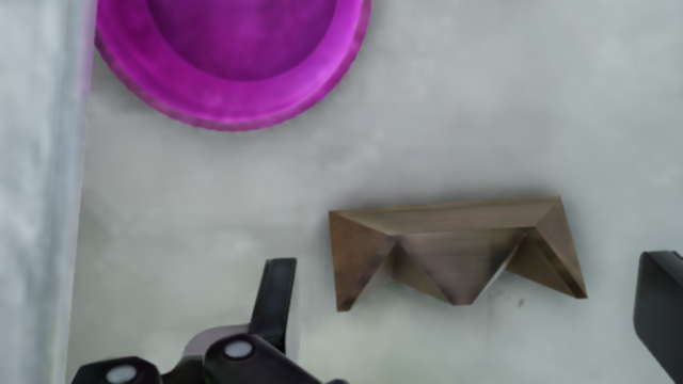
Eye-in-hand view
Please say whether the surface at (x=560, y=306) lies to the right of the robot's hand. Yes.
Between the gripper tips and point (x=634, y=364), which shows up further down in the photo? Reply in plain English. Point (x=634, y=364) is further down in the photo.
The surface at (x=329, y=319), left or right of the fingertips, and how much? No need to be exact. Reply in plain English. Measured sideways from the fingers, the position of the surface at (x=329, y=319) is 3 centimeters left.
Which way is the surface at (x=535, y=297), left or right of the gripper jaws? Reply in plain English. Relative to my fingers, the surface at (x=535, y=297) is on my right.
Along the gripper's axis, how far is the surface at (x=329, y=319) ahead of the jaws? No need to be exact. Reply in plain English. Looking down the gripper's axis, the fingertips are behind the surface at (x=329, y=319) by 2 centimeters.
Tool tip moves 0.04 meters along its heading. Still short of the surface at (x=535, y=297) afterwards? No.
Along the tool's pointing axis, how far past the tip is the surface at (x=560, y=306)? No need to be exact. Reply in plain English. The remaining forward travel before the fingers are even with the surface at (x=560, y=306) is 2 centimeters.
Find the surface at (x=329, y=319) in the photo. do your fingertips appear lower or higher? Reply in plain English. The fingertips are higher in the photo.
